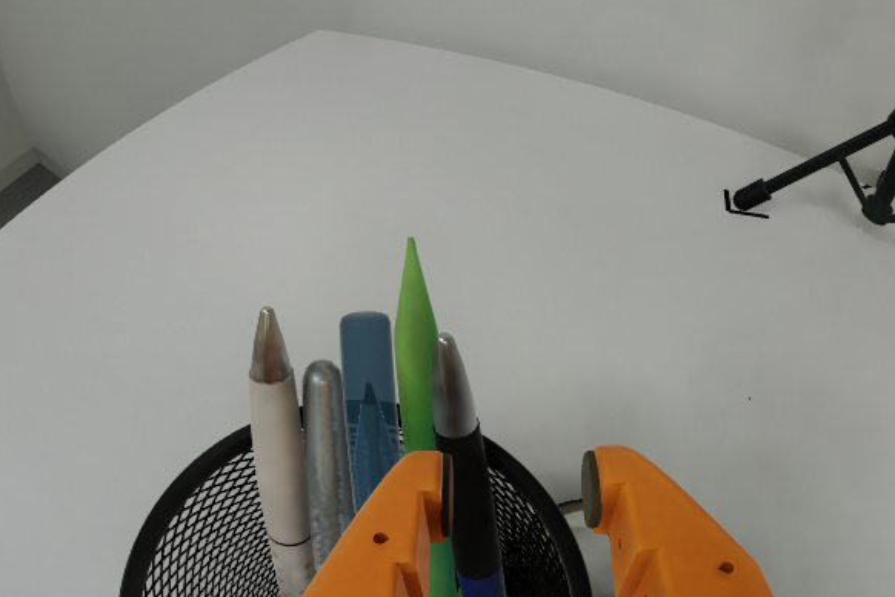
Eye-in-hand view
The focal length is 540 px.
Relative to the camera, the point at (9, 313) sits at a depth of 245 millimeters.
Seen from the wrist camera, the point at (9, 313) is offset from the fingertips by 323 millimeters to the left.
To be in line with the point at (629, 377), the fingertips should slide 56 millimeters to the right.
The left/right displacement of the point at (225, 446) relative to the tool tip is 63 millimeters to the left.
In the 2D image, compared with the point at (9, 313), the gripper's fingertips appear lower.
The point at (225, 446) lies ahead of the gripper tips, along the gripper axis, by 21 millimeters.
